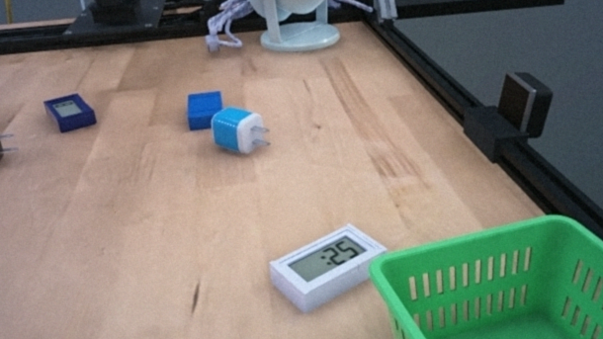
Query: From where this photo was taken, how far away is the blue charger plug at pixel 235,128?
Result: 0.461 m
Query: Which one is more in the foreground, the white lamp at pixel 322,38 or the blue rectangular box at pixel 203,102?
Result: The blue rectangular box
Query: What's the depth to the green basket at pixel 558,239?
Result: 0.277 m
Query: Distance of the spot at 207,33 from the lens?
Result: 0.809 m
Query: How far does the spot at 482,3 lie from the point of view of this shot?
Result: 0.838 m
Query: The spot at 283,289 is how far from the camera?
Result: 0.317 m
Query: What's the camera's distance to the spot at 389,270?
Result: 0.258 m
